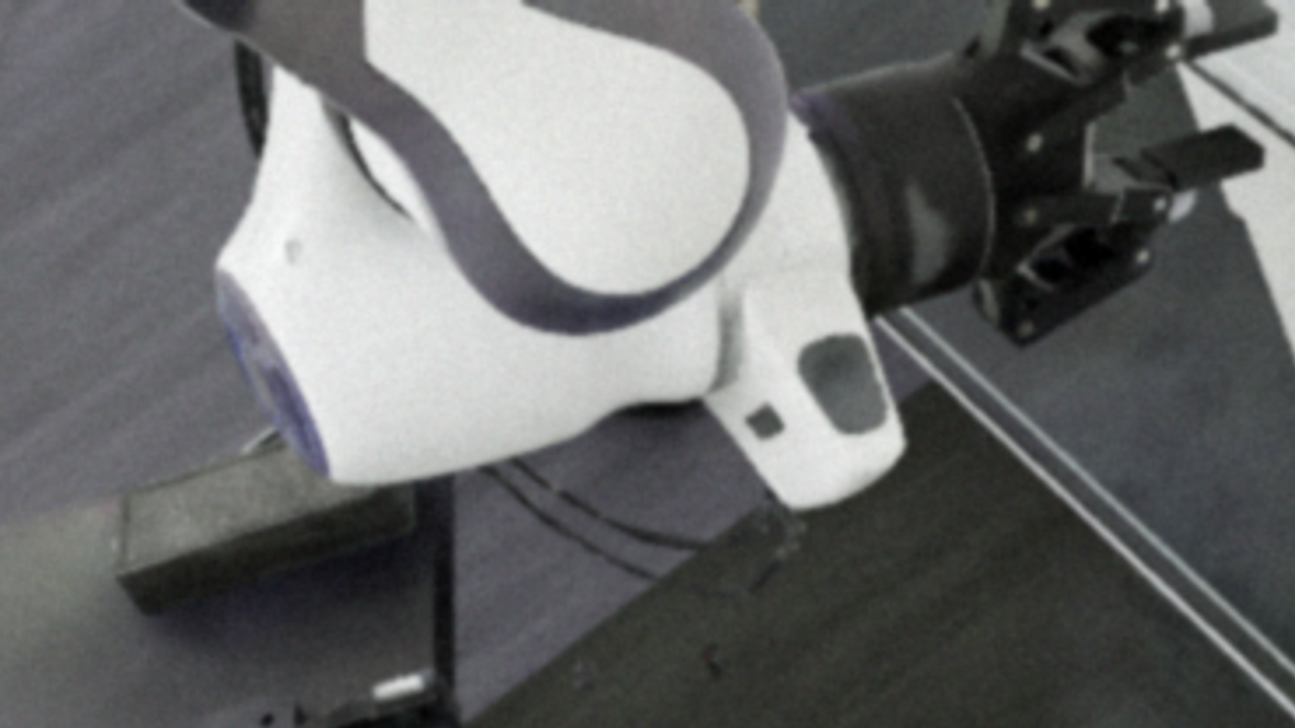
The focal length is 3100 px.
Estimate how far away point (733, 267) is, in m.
0.92
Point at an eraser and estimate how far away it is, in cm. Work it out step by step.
Location: (253, 505)
Edges: (240, 451), (281, 573)
Apparent span = sqrt((281 - 240)**2 + (573 - 451)**2) = 129 px
Real span ~ 5.6 cm
Distance = focal length * real span / apparent span = 3100 * 5.6 / 129 = 134.6 cm
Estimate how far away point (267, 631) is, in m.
1.26
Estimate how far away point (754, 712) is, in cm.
247.2
